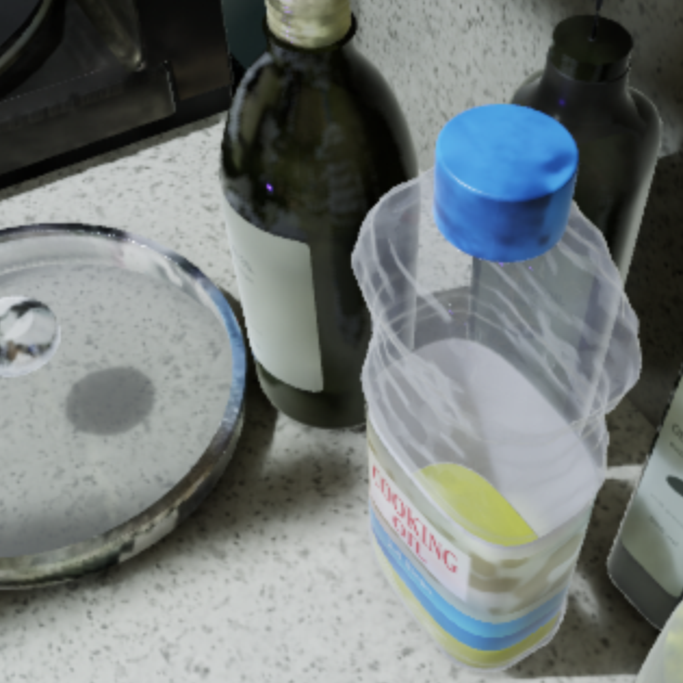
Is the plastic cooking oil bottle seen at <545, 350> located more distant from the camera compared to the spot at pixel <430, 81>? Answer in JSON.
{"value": false}
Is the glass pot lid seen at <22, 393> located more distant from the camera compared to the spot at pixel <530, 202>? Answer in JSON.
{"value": true}
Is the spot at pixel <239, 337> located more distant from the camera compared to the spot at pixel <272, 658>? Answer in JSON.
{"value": true}
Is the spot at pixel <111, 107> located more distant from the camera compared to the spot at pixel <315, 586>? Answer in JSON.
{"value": true}
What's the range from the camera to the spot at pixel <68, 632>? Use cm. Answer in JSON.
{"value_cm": 52}
